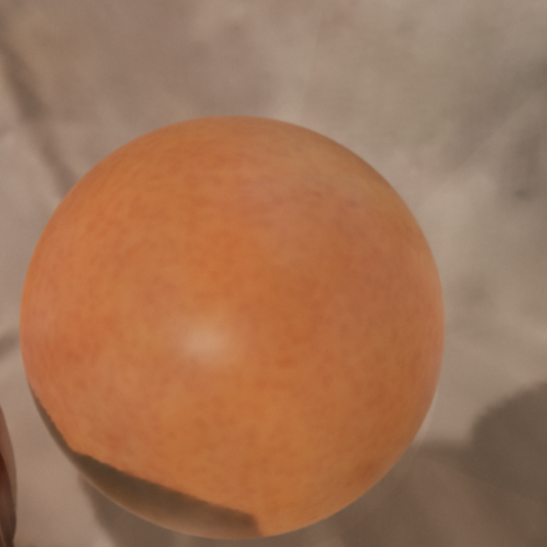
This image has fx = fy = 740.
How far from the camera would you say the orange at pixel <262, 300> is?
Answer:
11.5 cm
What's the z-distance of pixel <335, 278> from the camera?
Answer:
11.9 cm
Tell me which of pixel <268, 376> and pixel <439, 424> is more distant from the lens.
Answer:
pixel <439, 424>
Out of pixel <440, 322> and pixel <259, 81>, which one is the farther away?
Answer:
pixel <259, 81>
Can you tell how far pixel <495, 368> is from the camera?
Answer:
20.0 cm
